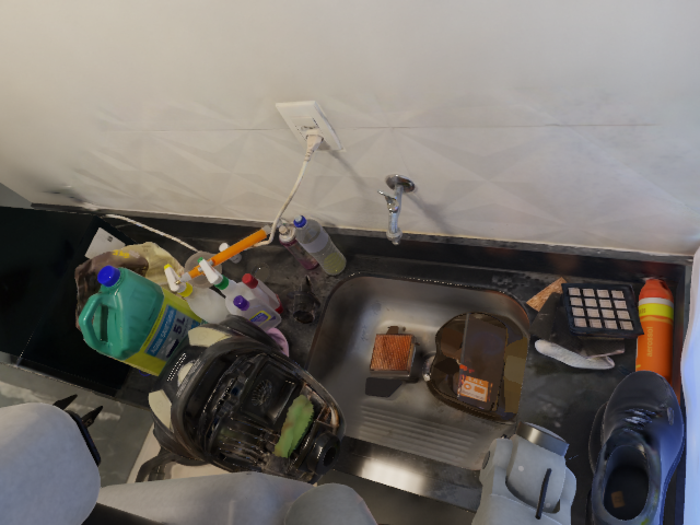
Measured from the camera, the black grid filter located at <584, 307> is 38.9 inches away.
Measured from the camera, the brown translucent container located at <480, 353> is 47.2 inches away.
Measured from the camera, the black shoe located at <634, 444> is 28.7 inches away.
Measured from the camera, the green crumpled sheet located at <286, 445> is 42.0 inches away.
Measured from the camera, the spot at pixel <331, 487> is 24.5 inches away.
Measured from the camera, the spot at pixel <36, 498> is 15.3 inches away.
